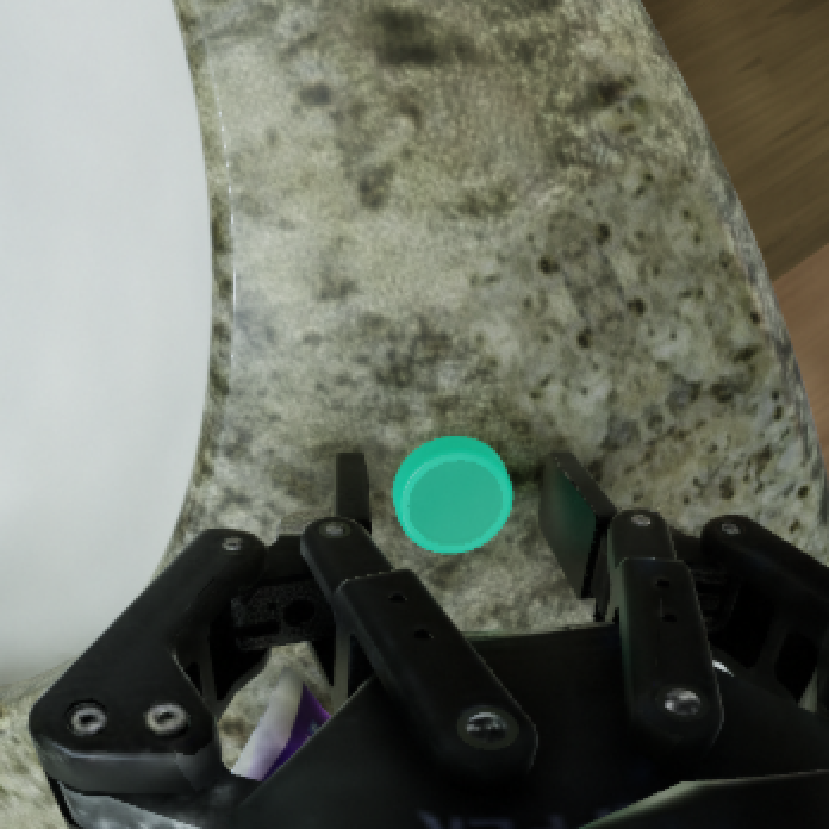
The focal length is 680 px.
Operator: The green round cap at (446, 482) less wide than 1 cm?
(A) Yes
(B) No
Robot: B
